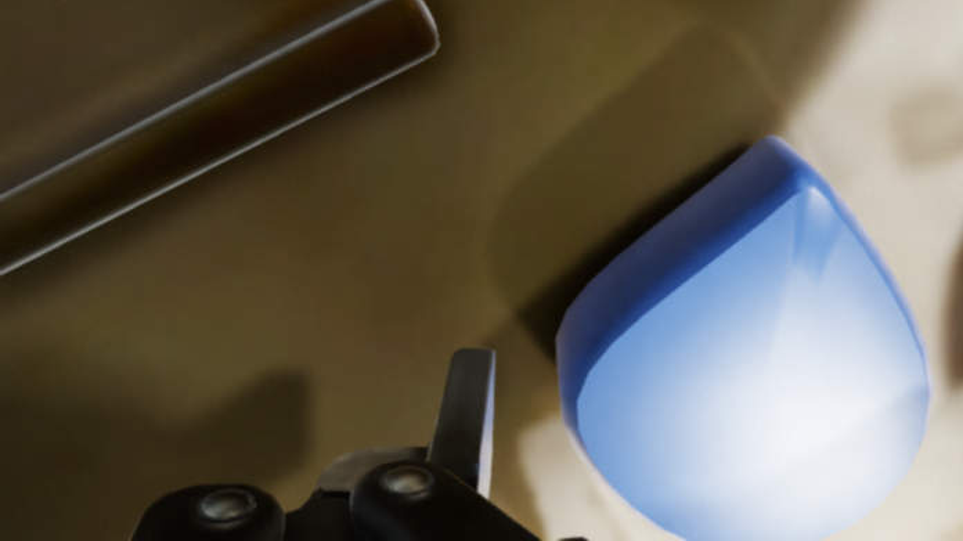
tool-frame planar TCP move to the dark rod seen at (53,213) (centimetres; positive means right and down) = (-12, -2)
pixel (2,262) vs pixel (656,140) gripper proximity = pixel (656,140)
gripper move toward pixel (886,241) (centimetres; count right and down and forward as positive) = (+3, -1, +4)
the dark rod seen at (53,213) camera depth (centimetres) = 19
